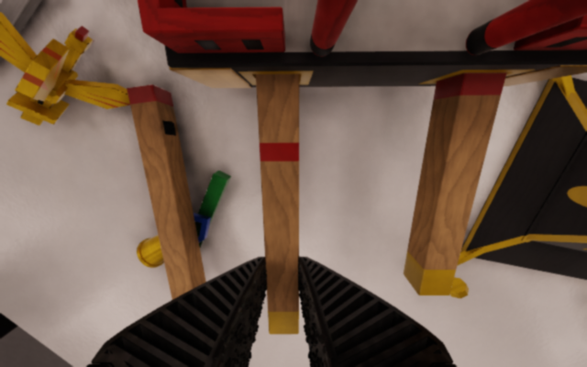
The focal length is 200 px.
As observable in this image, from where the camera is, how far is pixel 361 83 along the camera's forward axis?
76 millimetres

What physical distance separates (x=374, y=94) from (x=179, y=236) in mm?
151

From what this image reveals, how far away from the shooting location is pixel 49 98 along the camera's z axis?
10.6 cm

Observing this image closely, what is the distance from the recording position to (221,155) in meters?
0.14

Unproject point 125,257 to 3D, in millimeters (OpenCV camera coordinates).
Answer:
(-135, 59, 165)

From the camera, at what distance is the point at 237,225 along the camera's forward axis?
15.6 cm

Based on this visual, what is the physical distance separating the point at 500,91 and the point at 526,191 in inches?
4.90

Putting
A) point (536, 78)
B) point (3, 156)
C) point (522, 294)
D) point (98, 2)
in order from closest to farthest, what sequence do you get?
point (536, 78), point (98, 2), point (3, 156), point (522, 294)

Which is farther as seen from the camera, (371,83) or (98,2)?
(98,2)

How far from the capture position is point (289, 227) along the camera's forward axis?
0.244 feet

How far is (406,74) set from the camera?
6.2 cm

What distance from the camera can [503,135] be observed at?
137 mm

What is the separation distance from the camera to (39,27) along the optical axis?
120mm

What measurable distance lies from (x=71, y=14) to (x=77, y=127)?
0.07 m

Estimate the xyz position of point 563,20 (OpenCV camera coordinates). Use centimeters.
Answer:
(4.4, -2.7, 3.4)

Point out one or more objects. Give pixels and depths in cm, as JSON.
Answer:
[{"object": "phoenix", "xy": [59, 80], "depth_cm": 11.0}, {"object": "green bar", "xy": [204, 209], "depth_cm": 14.4}, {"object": "pole", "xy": [282, 159], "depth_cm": 6.7}]

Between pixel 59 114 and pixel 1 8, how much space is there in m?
0.06
